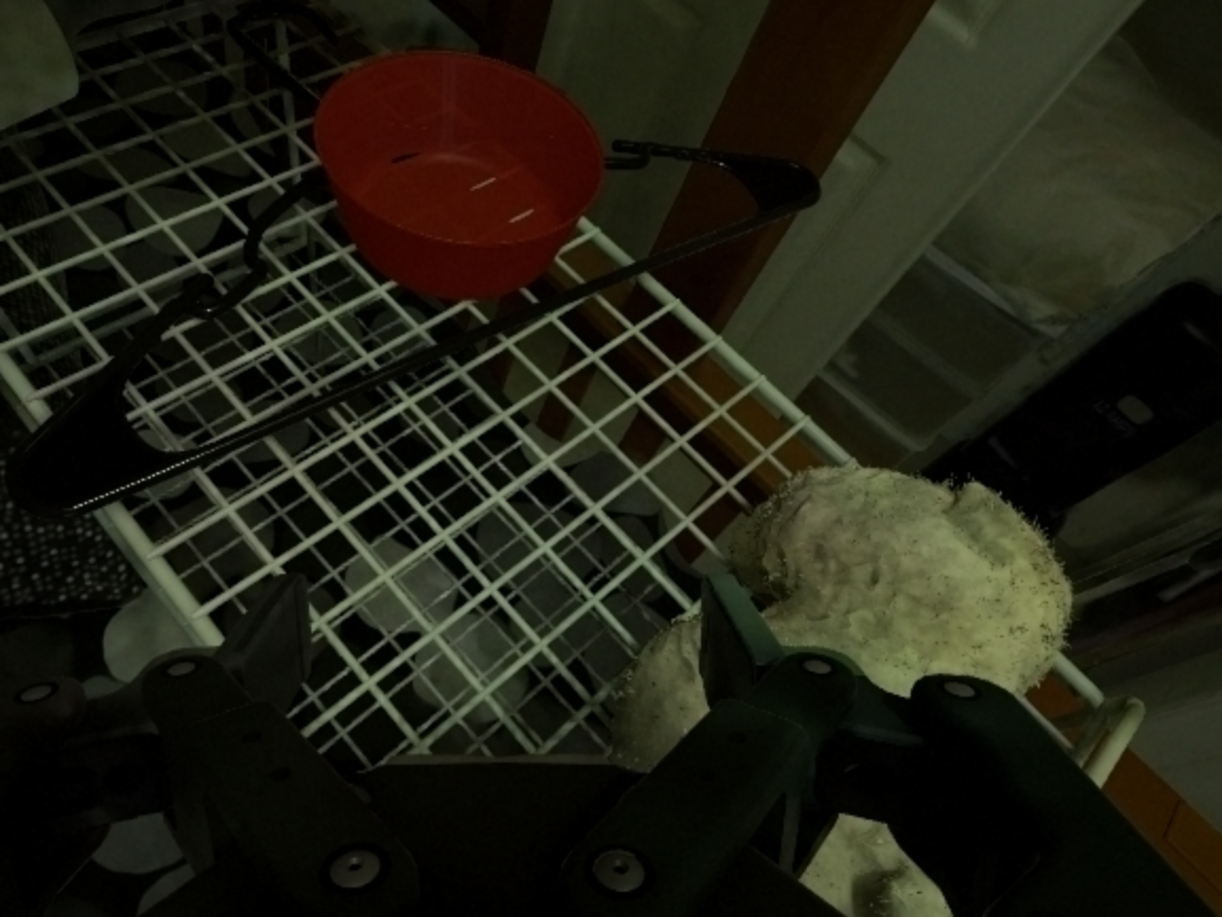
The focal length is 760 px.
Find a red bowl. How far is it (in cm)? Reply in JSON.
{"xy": [428, 227], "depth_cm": 34.9}
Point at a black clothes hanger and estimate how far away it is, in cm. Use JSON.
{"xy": [102, 450], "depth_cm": 26.9}
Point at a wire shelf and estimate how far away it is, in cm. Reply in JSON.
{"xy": [725, 352], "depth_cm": 34.8}
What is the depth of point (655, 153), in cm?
40.3
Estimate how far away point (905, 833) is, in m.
0.114
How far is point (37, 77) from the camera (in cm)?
32.1
